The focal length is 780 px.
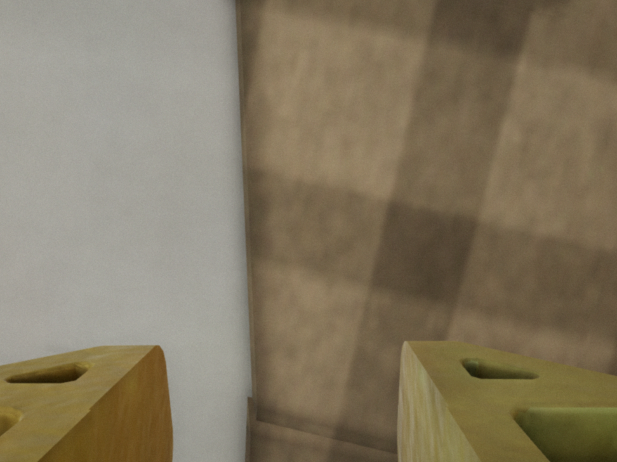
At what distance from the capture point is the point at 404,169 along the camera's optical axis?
0.124 meters

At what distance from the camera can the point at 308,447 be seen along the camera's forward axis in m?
0.133

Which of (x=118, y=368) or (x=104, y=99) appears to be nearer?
(x=118, y=368)

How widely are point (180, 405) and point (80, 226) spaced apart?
3.7cm

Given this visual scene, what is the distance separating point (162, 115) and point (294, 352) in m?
0.046

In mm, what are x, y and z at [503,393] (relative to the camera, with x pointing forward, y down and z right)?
(55, 11, 14)

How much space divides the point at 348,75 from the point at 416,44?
0.012 meters

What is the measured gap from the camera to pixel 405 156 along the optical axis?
0.405 ft

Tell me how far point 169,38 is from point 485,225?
61mm

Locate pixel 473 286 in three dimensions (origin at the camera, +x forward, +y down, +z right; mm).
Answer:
(125, 9, 27)

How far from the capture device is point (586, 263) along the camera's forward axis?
0.122 m

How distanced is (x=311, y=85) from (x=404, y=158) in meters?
0.019

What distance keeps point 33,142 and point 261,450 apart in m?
0.067

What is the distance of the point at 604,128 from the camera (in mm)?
119

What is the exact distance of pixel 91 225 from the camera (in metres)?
0.137

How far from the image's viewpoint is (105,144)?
0.134 meters

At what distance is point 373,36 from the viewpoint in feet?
0.397

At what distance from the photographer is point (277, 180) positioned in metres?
0.127

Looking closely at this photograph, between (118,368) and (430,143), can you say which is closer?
(118,368)

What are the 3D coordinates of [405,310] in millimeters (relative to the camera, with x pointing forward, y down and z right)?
(127, 13, 16)
